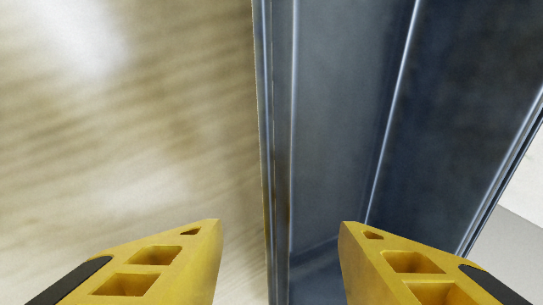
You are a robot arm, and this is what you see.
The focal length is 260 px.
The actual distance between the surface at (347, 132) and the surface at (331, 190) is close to 3.8 centimetres.
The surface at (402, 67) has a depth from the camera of 13.6 centimetres.
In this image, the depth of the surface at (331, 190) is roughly 15.6 centimetres.
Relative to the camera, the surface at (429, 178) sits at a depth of 14.8 centimetres.
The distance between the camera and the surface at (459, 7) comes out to 11.1 centimetres.
